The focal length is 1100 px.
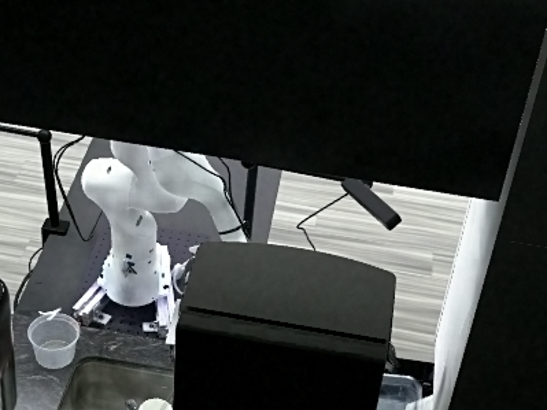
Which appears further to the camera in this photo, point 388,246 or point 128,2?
point 388,246

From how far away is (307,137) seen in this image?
142.3 centimetres

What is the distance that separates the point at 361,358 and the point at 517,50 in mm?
574

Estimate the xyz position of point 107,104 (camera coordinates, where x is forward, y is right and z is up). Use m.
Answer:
(1.437, -0.217, 0.131)

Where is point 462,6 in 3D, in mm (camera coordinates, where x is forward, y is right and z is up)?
(1277, 218, 229)

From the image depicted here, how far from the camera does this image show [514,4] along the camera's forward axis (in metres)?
1.27

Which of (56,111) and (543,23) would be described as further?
(56,111)

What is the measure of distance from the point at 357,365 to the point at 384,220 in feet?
2.45

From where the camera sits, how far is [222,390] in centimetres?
175.6

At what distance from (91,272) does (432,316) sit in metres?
1.52

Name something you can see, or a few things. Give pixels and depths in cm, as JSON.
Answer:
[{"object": "clear plastic tub", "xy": [50, 354], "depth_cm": 247.4}]

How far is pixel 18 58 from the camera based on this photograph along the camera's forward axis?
1.41 metres

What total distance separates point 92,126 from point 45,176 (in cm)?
152.6

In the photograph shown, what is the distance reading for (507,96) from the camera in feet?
4.40

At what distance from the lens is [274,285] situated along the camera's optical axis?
1766 millimetres

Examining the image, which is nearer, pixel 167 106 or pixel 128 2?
pixel 128 2

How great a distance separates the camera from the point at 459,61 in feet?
4.34

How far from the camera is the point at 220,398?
1769 millimetres
